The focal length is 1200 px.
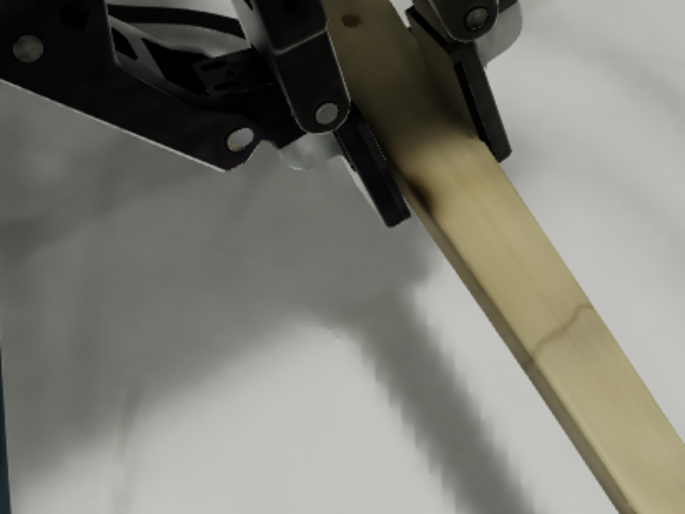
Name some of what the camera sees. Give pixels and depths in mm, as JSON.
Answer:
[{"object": "black power cord", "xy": [142, 14], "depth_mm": 404}, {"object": "wooden spatula", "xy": [680, 499], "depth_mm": 227}]

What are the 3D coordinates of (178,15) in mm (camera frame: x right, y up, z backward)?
(-54, 80, -400)

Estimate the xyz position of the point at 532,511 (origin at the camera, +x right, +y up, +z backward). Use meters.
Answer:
(0.051, -0.069, -0.325)

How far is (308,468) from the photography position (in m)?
0.336

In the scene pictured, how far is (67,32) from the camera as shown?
209 mm

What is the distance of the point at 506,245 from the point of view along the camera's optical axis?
0.255 m

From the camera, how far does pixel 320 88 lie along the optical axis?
23.9 cm

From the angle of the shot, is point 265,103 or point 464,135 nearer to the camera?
point 265,103

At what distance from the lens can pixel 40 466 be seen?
1.126ft

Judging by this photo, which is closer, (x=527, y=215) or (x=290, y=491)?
(x=527, y=215)

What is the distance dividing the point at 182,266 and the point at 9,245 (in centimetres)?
5.7

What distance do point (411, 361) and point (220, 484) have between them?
0.065 m

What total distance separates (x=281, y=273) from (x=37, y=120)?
0.342 ft

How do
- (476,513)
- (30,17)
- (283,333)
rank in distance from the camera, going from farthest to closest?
(283,333), (476,513), (30,17)

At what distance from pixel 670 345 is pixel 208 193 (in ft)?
0.485

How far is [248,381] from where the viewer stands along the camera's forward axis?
35.0cm

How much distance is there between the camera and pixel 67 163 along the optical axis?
392mm

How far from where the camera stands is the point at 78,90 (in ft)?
0.713
